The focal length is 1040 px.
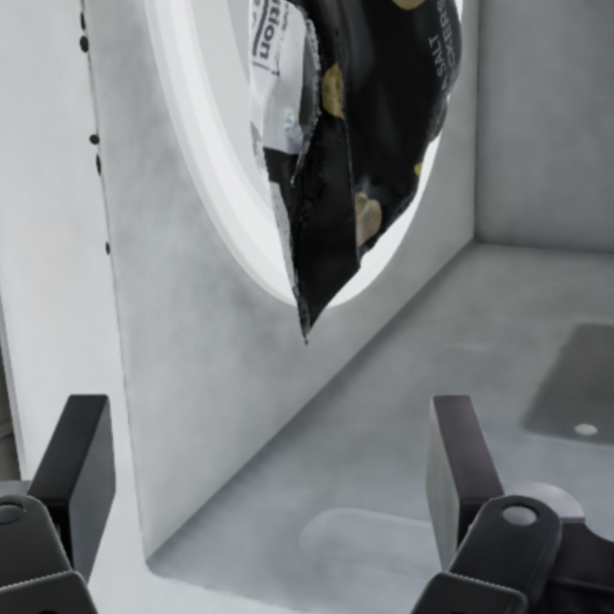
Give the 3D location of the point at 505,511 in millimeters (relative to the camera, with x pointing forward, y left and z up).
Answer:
(147, -28, -29)

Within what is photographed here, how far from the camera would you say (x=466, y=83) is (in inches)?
21.09

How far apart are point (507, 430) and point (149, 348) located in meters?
0.147

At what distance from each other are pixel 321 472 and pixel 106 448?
6.59 inches

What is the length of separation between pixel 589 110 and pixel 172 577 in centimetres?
35.3

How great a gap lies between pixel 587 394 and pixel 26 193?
228 millimetres

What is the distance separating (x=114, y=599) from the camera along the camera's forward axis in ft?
0.983

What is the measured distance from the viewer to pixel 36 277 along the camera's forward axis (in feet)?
0.890

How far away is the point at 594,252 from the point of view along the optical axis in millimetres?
558

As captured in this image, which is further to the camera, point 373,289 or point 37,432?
point 373,289

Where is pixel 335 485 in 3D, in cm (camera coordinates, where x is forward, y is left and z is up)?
(33.6, -0.9, -5.8)

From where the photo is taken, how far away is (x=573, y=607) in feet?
0.464

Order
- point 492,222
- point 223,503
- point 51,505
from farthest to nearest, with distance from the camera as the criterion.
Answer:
point 492,222
point 223,503
point 51,505

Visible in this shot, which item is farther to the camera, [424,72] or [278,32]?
[424,72]

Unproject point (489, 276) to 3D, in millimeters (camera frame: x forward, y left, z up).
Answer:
(529, -92, 16)

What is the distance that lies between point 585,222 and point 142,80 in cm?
34.6

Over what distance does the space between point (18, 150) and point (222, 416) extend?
10.7 cm

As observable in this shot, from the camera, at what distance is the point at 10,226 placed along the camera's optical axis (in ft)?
0.883

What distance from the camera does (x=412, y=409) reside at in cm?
38.7

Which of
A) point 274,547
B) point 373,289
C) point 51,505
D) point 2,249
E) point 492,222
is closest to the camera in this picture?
point 51,505

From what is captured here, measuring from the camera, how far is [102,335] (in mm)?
269

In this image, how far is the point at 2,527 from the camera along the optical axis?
0.465 ft

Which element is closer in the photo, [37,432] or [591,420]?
[37,432]
